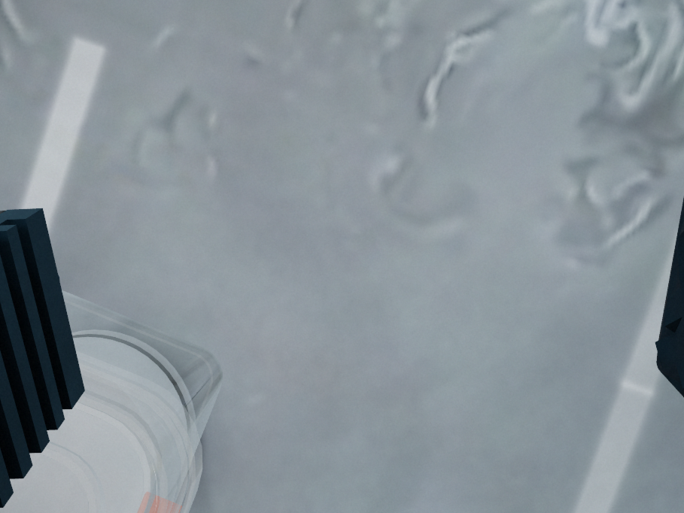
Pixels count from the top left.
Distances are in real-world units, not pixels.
Distance between the spot at x=25, y=237 and the spot at x=27, y=432 please
A rough figure will do. Don't use digits.
Answer: two centimetres
Depth to the spot at x=25, y=317, please. A rough figure will do. Don't use digits.
Answer: six centimetres
How far does the spot at x=682, y=348 lie from the point of view of this shot? A rough figure will do. Don't use digits.
Answer: seven centimetres
From this vantage point, how far off is the spot at x=27, y=432? A rough figure will do. Don't use digits.
Answer: six centimetres
Tell me how far it is between the spot at x=42, y=372 and the spot at x=682, y=348. A rough figure will do. Don't use digits.
Answer: seven centimetres
camera to the spot at x=25, y=237 distance pls
A rough figure will do. Don't use digits.
Answer: six centimetres
Need depth of the spot at x=77, y=384 from the camera. A rough figure will do. Don't use digits.
Answer: seven centimetres
Can you tell how far the spot at x=42, y=372 is from the camera? A rough figure will do. Don't use digits.
Answer: seven centimetres
